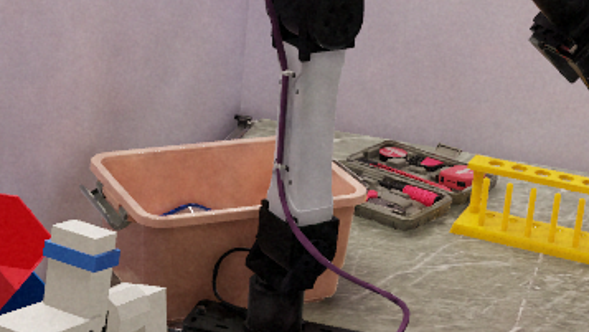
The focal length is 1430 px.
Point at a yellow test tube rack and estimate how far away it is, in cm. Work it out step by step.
Location: (489, 223)
Edge pixels: (540, 252), (558, 172)
Apparent size = sqrt((558 - 540)**2 + (252 - 172)**2) = 82 px
Physical size ~ 11.3 cm
Depth = focal length * physical size / apparent size = 1430 * 11.3 / 82 = 197.1 cm
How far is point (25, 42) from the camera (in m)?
1.555
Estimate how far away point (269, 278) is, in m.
1.564
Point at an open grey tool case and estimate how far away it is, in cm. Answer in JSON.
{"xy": [385, 215], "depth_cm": 195.2}
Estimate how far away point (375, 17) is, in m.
2.241
